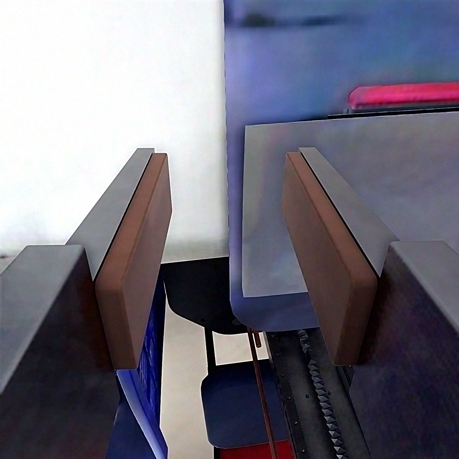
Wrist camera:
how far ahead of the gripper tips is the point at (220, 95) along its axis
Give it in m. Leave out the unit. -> 0.04
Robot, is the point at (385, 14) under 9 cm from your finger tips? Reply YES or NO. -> YES.
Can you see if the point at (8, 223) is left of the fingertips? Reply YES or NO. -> YES.
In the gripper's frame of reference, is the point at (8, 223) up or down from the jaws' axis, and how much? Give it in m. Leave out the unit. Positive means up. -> -0.03
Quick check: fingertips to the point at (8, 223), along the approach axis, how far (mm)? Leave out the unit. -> 36
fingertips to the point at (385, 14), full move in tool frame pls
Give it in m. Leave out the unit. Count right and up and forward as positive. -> 0.04, 0.03, 0.04
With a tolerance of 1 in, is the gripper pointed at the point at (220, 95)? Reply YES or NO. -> YES.
